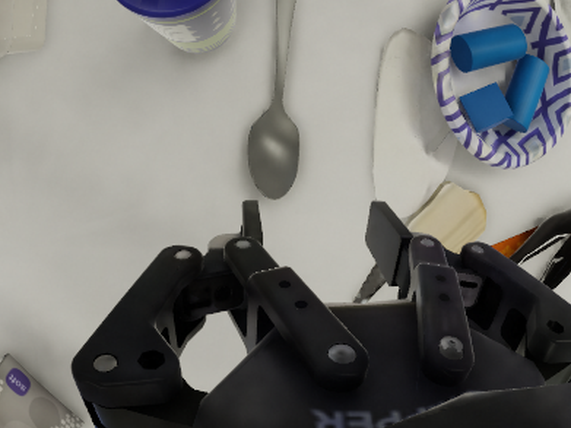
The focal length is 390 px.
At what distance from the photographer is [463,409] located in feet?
0.13

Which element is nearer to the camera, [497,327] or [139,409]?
[139,409]

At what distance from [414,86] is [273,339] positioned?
0.821ft

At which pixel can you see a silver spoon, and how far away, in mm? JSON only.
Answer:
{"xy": [278, 162], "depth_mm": 275}

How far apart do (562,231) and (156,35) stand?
0.39m

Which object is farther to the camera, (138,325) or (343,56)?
(343,56)

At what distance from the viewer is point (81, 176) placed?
0.27 meters

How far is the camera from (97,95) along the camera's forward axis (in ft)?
0.82

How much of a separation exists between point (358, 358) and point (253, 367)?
0.073ft

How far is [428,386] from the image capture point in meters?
0.07

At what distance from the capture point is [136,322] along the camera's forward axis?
0.08m

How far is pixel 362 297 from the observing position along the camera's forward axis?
12.82 inches

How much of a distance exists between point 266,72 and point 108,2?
12.8 cm

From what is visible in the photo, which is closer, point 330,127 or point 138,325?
point 138,325

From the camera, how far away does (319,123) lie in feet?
0.91

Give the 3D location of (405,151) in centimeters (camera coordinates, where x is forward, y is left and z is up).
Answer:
(29.2, -9.4, 4.9)

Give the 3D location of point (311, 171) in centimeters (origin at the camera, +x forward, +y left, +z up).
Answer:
(28.9, -2.0, 3.2)

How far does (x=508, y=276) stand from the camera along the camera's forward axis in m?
0.11
